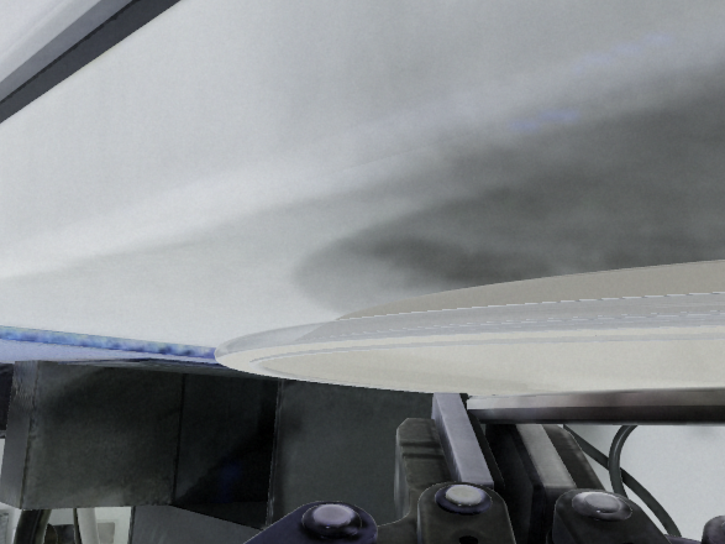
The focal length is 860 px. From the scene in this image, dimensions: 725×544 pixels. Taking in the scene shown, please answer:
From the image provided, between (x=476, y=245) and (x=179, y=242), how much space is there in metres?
0.045

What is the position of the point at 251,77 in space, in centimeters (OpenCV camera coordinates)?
(-1.4, -2.4, 10.5)

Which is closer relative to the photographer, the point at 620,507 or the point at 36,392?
the point at 620,507

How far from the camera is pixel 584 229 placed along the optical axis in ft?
0.355

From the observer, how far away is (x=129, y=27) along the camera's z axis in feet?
0.654

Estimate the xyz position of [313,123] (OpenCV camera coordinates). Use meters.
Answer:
(-0.005, -0.016, 0.093)

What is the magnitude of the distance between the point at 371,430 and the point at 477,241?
14.15 inches

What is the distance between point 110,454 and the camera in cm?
49.3

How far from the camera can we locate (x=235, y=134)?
0.347ft

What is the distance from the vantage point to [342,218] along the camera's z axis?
0.109 metres

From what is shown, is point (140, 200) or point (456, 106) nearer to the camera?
point (456, 106)

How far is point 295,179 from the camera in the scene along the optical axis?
3.81 inches

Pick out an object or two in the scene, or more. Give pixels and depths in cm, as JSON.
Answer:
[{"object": "black power cord", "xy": [620, 438], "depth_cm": 57.8}]

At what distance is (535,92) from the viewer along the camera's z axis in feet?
0.232

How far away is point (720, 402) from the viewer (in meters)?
0.105

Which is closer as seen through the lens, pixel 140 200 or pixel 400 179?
pixel 400 179

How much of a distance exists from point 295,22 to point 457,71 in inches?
1.15
